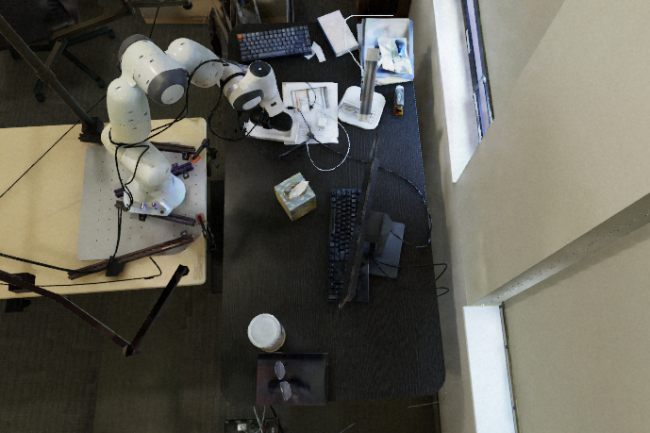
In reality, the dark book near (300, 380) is 0.17 m wide.
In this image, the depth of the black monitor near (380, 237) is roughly 1.73 m.
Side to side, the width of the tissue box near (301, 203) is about 0.13 m.
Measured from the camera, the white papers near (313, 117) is 2.15 m away.
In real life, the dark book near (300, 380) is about 0.24 m long.
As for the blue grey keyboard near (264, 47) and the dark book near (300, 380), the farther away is the blue grey keyboard.
